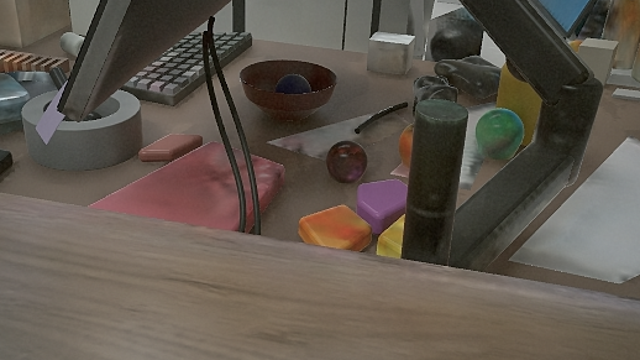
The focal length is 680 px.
What's the distance to the spot at pixel x=298, y=208 from the camera position?
Answer:
0.69 m
From the camera, how far is the reddish-brown bowl @ x=266, y=81?
Answer:
0.92 m
The green ball @ x=492, y=132 or the spot at pixel x=227, y=176, which one's closer?
Answer:
the spot at pixel x=227, y=176
